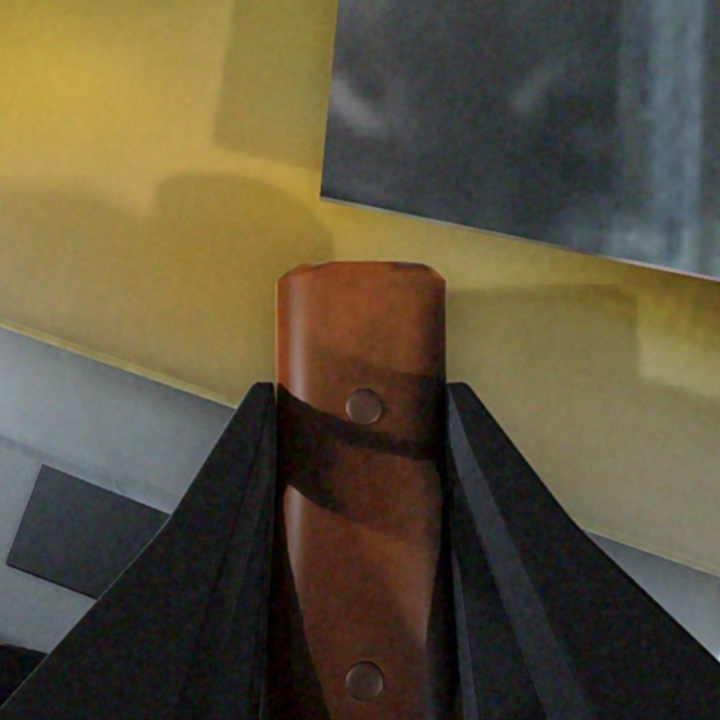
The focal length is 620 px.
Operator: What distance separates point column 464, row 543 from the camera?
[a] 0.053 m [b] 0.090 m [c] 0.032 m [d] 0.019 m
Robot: b
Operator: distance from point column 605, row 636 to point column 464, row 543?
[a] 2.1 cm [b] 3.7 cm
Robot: b
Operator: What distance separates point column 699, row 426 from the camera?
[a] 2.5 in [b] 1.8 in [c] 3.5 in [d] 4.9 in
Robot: d
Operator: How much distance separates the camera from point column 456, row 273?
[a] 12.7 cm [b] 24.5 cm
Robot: a
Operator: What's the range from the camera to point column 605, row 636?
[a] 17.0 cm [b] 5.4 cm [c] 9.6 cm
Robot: b
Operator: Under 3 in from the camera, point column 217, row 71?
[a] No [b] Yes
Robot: a
